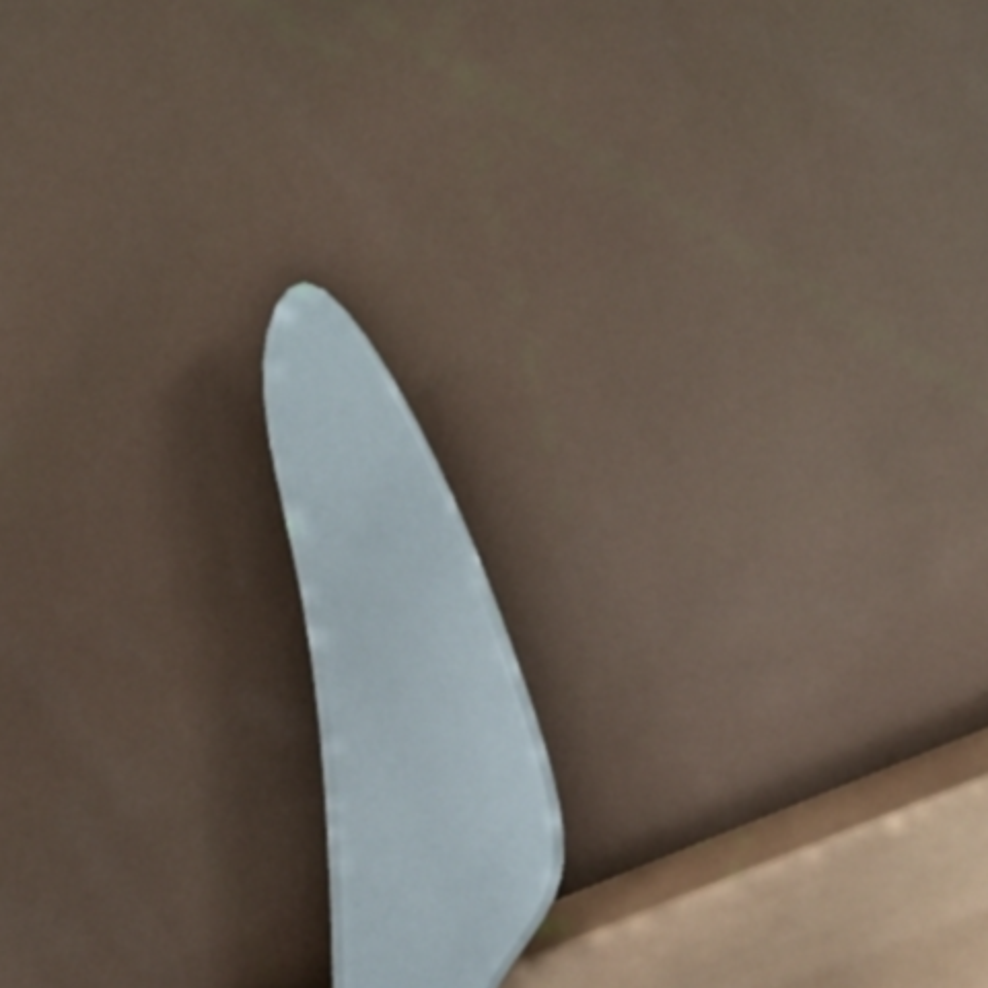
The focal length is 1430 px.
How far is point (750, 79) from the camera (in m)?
0.168
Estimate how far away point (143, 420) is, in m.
0.174
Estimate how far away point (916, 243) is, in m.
0.171
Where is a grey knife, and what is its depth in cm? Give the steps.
Location: (447, 939)
Edge pixels: (323, 775), (547, 756)
Size in pixels = sqrt((547 - 323)^2 + (775 - 756)^2) = 225 px
True size: about 2.6 cm
Depth = focal length * true size / size in pixels = 1430 * 2.6 / 225 = 16.5 cm
